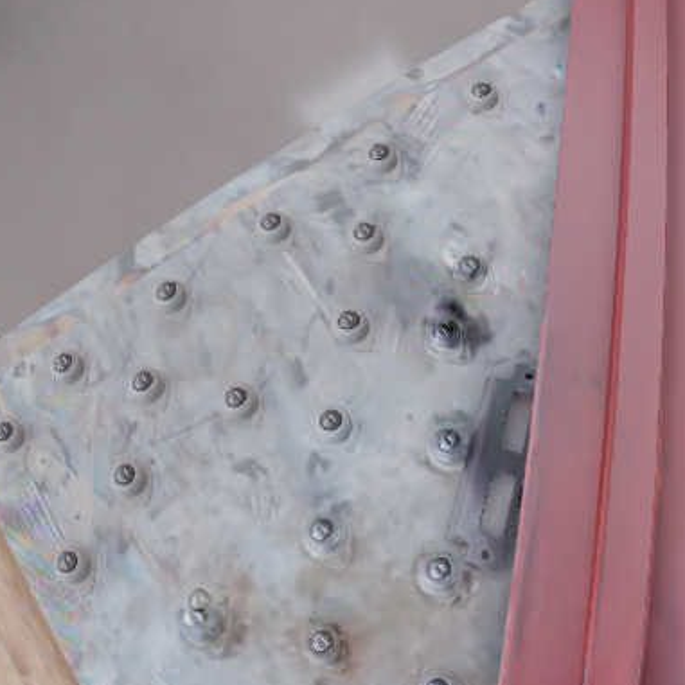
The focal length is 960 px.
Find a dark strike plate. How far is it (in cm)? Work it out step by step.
Location: (475, 477)
Opposite edges: (470, 564), (520, 363)
Size in pixels = sqrt((520 - 470)**2 + (564 - 363)**2) = 207 px
Physical size ~ 14.2 cm
Depth = focal length * physical size / size in pixels = 960 * 14.2 / 207 = 65.9 cm
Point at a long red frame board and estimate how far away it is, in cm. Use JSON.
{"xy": [651, 142], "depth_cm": 66.6}
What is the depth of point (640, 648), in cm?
51.0
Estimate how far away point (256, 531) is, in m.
0.618
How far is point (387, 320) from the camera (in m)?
0.679
